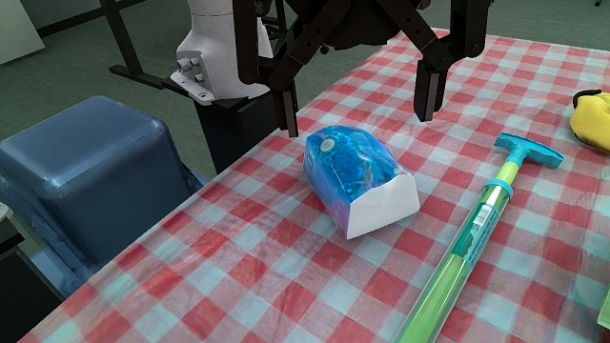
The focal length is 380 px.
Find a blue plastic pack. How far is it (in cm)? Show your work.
Pixel: (348, 161)
Edge pixels: (327, 126), (389, 223)
Size in the image = sqrt((389 - 327)^2 + (223 - 126)^2) = 115 px
Real size ≈ 13.5 cm
Distance = focal length * real size / size in the image = 380 * 13.5 / 115 = 44.6 cm
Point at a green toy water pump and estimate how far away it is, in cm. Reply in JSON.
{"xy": [457, 270], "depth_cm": 33.6}
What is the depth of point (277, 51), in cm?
24.0
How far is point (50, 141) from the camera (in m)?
0.570
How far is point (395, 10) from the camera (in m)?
0.203
